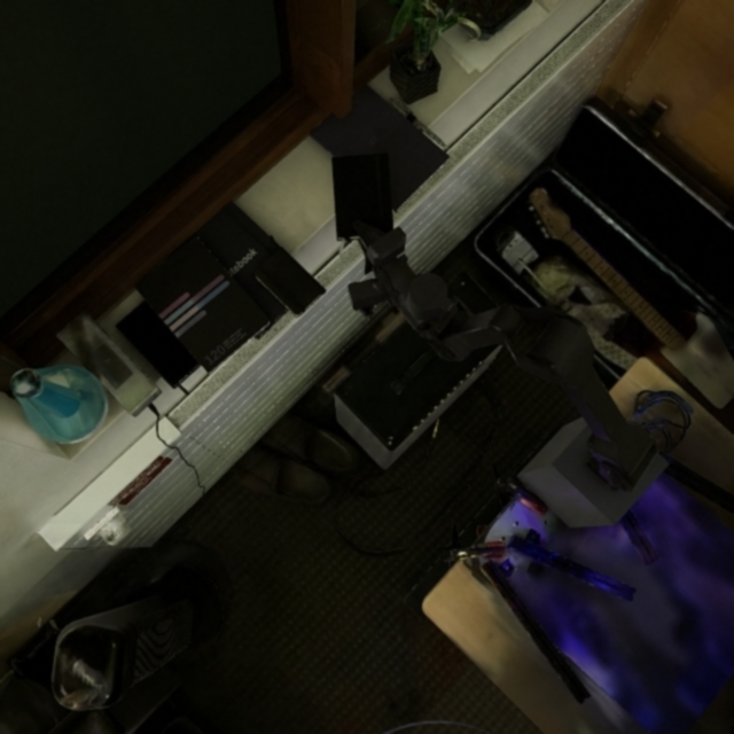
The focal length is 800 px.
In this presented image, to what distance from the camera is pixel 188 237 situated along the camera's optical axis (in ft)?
4.456

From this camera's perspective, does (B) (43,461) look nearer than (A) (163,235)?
Yes

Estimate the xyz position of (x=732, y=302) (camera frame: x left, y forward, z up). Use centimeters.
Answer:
(-109.8, 241.5, 19.5)

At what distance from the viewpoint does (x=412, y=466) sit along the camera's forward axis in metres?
2.388

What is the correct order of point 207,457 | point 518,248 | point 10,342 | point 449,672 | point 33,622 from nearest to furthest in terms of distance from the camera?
point 10,342 → point 207,457 → point 33,622 → point 449,672 → point 518,248

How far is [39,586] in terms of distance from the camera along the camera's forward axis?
1.773m

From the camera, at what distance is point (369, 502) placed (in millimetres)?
2361

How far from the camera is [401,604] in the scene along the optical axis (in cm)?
230.4

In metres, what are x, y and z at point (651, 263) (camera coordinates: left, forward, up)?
(-0.868, 2.448, 0.316)

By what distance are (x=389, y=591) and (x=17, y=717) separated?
0.996 metres

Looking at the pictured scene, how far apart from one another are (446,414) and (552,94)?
99.7 centimetres

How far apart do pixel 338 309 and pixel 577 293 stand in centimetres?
94.3

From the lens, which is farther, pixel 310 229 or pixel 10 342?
pixel 310 229

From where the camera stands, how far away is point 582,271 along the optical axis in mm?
2477

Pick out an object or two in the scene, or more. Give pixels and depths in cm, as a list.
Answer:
- humidifier (62, 390): 114.5 cm
- black notebook (186, 281): 132.8 cm
- slipper (284, 466): 231.4 cm

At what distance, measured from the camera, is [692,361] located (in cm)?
237.1

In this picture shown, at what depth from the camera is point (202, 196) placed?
138.9cm

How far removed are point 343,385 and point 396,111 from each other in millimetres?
760
